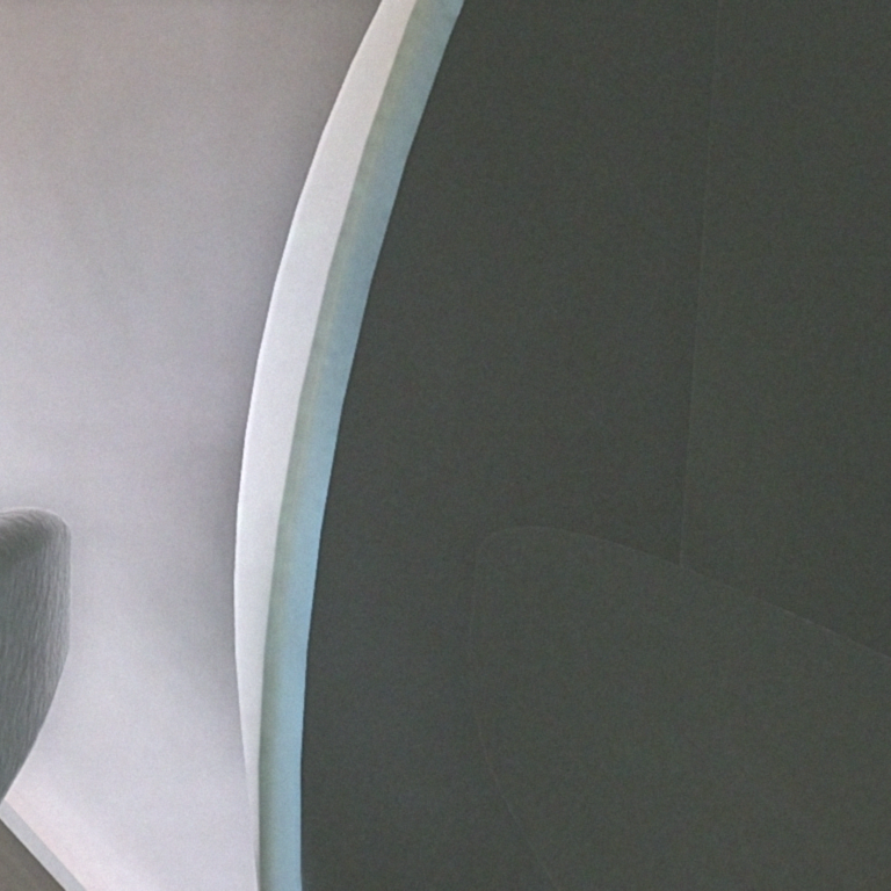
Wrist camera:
Q: how far are the fingertips from the surface at (692, 274), in m? Reply in plain English.

approx 0.072 m

The surface at (647, 355): left or right of the hand? Reply in plain English.

I'm going with right.

In the end effector frame, what up/down move lines me up with the surface at (647, 355), in m? Reply in plain English.

Roughly 0.014 m up.

The surface at (647, 355) — depth, in m? Reply in plain English.

It's roughly 0.153 m from the lens.

